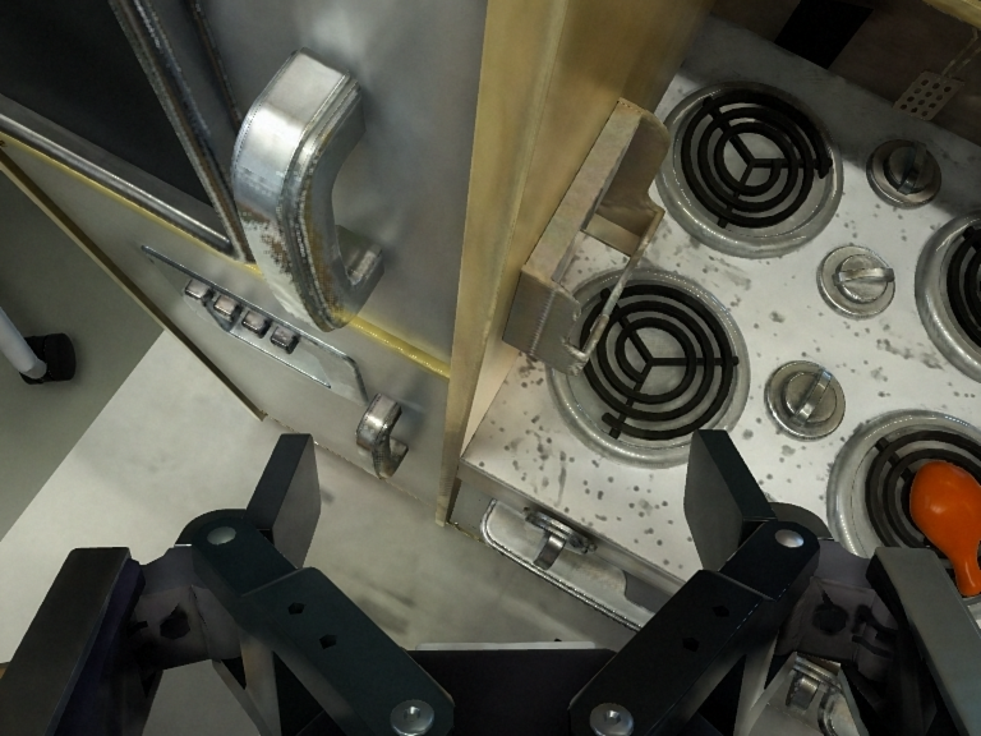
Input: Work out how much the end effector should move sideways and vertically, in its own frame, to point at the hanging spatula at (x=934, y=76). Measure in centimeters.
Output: Move the gripper 26.4 cm to the right and 4.4 cm up.
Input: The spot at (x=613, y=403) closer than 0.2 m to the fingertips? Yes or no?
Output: no
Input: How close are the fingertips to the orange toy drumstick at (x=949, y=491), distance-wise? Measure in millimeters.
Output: I estimate 394 mm.
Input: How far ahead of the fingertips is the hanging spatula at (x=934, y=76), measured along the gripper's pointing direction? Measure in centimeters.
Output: 34.8 cm from the fingertips.
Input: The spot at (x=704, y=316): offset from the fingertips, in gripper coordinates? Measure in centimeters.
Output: The fingertips will meet the spot at (x=704, y=316) after a gripper-frame move of 13.6 cm to the right, 10.0 cm down and 32.1 cm forward.
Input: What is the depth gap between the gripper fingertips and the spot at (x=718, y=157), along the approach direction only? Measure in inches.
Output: 15.6 in from the fingertips.
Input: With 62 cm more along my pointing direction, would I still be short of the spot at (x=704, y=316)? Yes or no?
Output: no
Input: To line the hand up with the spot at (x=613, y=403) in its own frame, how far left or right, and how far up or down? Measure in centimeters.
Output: The alignment correction needed for the spot at (x=613, y=403) in the end effector's frame is 7.4 cm to the right and 14.1 cm down.
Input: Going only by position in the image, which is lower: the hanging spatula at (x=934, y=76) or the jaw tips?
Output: In the image, the jaw tips appear lower than the hanging spatula at (x=934, y=76).
